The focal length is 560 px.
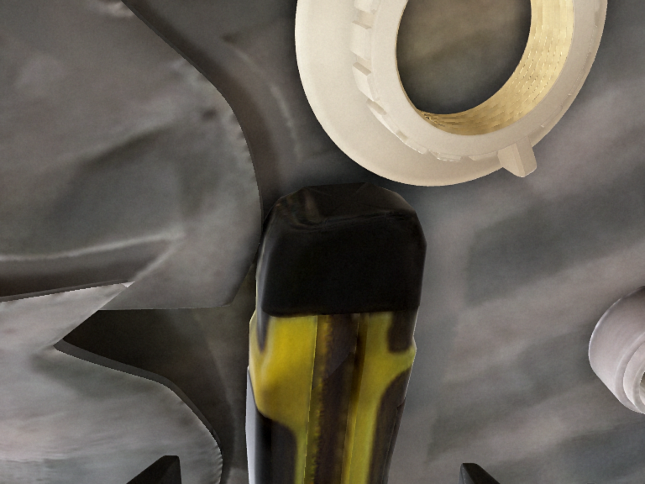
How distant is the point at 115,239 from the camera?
9.3 centimetres

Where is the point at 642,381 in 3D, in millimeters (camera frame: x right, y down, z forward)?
(89, 39, 156)

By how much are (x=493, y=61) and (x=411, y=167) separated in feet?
0.089

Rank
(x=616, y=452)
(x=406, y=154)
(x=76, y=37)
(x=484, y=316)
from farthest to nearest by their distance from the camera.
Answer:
(x=616, y=452) > (x=484, y=316) > (x=406, y=154) > (x=76, y=37)

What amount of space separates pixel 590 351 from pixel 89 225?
130mm

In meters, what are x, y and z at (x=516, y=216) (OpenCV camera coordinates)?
(0.045, -0.006, 0.129)

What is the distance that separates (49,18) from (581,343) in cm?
14.3

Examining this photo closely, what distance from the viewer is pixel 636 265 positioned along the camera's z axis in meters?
0.141

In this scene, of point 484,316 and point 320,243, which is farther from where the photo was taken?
point 484,316

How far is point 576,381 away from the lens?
15.6 cm

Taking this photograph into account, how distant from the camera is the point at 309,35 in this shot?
0.094m

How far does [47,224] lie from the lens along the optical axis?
0.089 m

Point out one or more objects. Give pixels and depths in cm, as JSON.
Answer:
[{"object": "cream flanged lock nut", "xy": [346, 91], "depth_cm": 9.9}]

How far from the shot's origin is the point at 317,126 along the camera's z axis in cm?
11.0

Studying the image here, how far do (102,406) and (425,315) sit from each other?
0.249 feet

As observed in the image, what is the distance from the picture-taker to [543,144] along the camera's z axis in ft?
0.398

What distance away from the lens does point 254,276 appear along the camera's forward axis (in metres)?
0.122

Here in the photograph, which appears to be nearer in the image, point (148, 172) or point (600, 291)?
point (148, 172)
